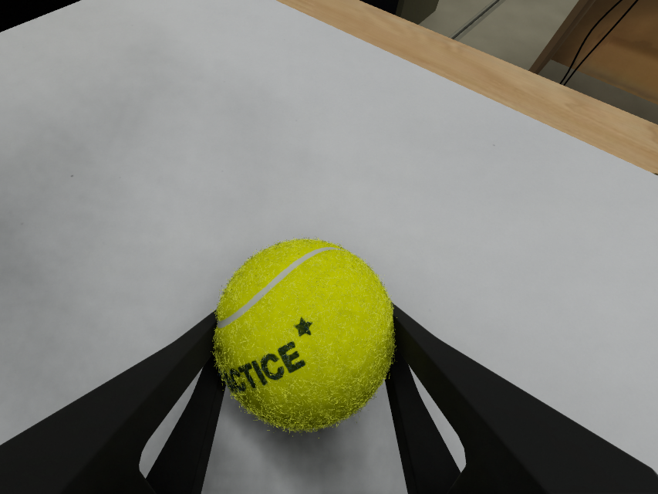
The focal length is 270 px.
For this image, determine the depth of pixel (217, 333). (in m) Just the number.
0.083
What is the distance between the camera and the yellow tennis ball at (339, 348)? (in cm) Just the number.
7.2
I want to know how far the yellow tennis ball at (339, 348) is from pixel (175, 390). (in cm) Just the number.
4.2
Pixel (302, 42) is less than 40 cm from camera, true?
Yes.
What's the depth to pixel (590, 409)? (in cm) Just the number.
13.6
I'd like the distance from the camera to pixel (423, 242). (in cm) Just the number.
17.0
